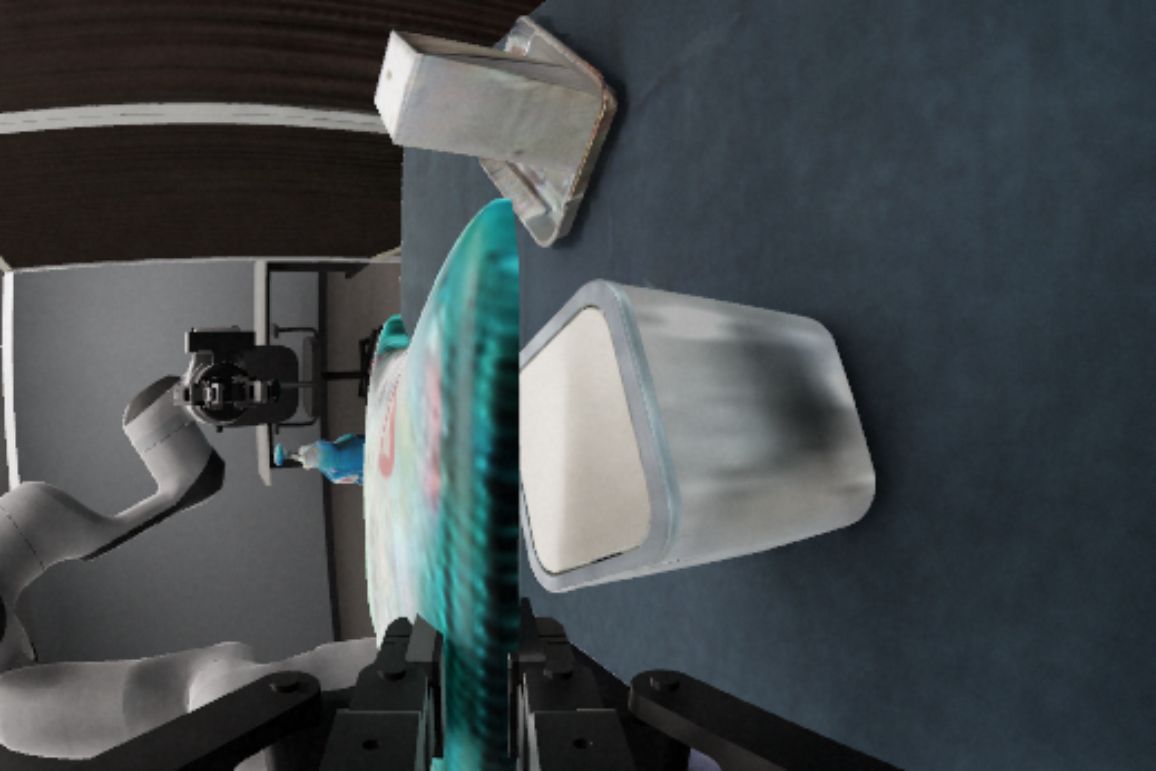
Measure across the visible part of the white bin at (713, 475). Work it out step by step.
True span ≈ 13.1 cm
Edge pixels: (656, 290), (711, 561)
Span in the image = √((711 - 656)² + (561 - 290)²) = 277 px
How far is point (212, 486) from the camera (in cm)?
86.7
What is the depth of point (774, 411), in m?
0.315
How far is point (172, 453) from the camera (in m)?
0.826
